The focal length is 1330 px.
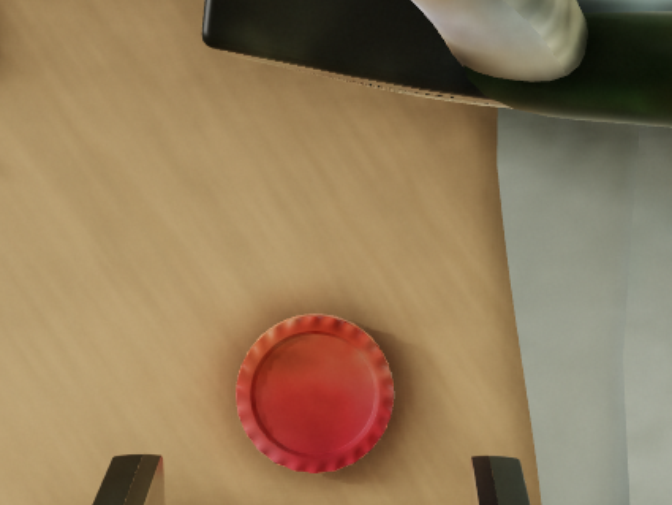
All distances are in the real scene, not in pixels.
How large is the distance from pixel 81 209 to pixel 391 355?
0.231 ft

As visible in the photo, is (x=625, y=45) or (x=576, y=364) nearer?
(x=625, y=45)

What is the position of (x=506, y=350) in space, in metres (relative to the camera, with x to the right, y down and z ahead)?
(0.035, 0.020, 0.275)

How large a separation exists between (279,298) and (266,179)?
0.081 ft

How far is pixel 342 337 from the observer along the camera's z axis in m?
0.27

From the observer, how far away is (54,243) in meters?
0.28

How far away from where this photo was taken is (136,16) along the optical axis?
0.897 feet

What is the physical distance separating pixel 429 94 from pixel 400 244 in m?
0.05

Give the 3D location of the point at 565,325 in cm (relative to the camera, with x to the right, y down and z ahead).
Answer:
(4.7, 1.5, 27.1)

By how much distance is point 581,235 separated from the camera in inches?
10.63

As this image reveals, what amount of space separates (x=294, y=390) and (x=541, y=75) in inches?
3.53

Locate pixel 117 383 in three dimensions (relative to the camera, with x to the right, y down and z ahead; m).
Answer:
(-0.045, 0.027, 0.276)

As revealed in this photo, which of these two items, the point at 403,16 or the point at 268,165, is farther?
the point at 268,165

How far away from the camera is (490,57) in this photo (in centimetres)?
20.5

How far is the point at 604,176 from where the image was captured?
0.885ft

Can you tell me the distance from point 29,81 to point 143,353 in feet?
0.20

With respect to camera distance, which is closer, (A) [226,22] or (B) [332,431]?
(A) [226,22]

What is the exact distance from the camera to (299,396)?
0.886 feet

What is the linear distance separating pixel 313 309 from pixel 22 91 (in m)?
0.07

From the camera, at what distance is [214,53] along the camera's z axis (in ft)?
0.90

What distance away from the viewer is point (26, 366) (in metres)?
0.28
